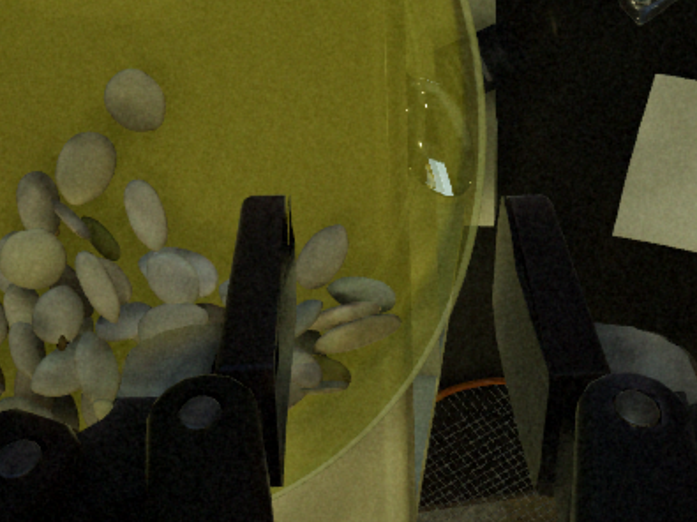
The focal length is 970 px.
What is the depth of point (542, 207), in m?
0.137
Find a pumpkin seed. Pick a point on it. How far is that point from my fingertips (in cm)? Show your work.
Where the fingertips would meet: at (395, 242), depth: about 14.8 cm
Pumpkin seed: at (145, 203), depth: about 20.3 cm
Forward = object depth - fingertip depth = 20.3 - 14.8 = 5.5 cm
Right of the fingertips: about -4.9 cm
Down from the fingertips: about -0.2 cm
Straight-line distance = sqrt(forward^2 + right^2 + down^2) = sqrt(5.5^2 + (-4.9)^2 + (-0.2)^2) = 7.4 cm
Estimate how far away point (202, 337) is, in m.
0.119
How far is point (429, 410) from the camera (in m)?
0.548
